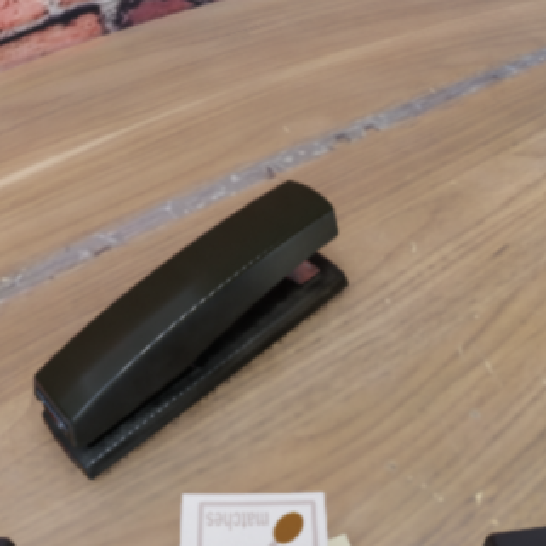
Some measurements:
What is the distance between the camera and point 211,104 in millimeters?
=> 442mm.
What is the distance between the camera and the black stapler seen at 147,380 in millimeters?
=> 238mm.
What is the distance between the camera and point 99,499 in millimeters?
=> 235mm.
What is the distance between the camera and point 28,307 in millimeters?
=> 308mm.
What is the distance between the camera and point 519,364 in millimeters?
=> 277mm.
